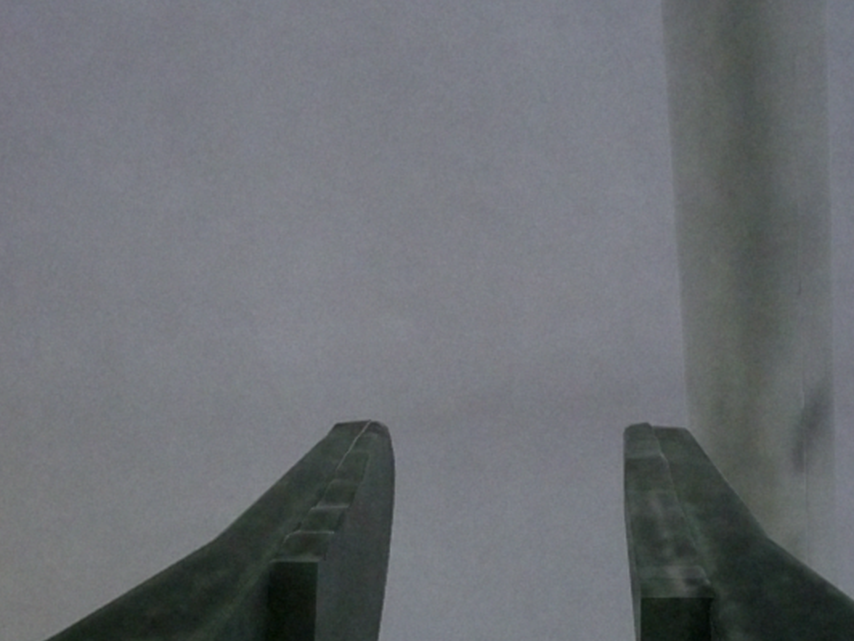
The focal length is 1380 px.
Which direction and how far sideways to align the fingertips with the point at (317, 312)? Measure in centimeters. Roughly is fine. Left by 10 centimeters.
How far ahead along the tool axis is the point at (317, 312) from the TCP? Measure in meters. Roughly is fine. 0.27 meters.
